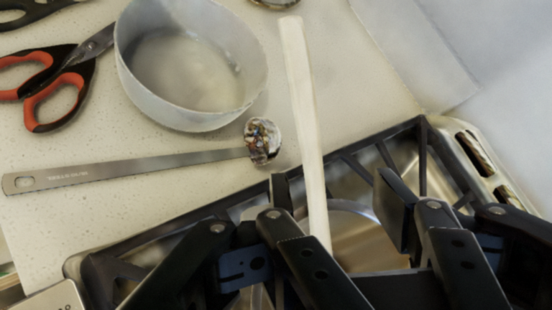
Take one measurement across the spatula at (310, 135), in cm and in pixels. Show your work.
Real size ≈ 1.7 cm
Edges: (297, 138), (320, 134)
Size in the image = √((320 − 297)² + (138 − 134)²) = 23 px
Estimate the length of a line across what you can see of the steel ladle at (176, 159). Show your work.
Real size ≈ 25.3 cm
Edges: (32, 192), (280, 136)
Size in the image = √((280 − 32)² + (192 − 136)²) = 254 px
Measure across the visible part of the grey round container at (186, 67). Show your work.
Real size ≈ 17.6 cm
Edges: (117, 66), (268, 66)
Size in the image = 268 − 117 = 151 px
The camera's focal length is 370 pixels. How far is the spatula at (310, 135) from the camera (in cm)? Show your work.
Distance = focal length × real size / size in the image = 370 × 1.7 / 23 = 27.3 cm
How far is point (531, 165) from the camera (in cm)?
57.4
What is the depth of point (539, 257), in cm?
11.3
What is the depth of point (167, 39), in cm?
48.6
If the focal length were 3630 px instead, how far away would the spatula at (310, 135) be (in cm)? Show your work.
Distance = focal length × real size / size in the image = 3630 × 1.7 / 23 = 268.3 cm
